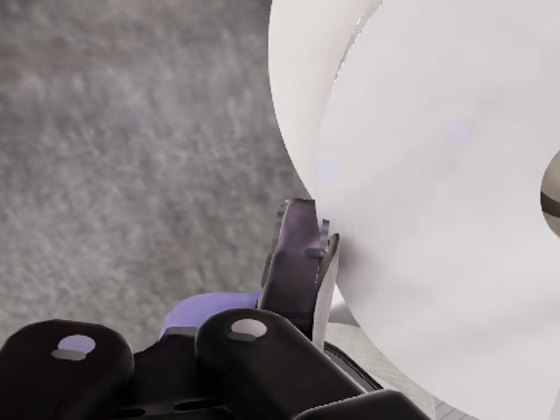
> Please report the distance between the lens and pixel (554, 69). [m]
Maybe 0.132 m.
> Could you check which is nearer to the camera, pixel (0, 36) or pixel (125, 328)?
That's pixel (0, 36).
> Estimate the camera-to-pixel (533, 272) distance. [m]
0.145 m.
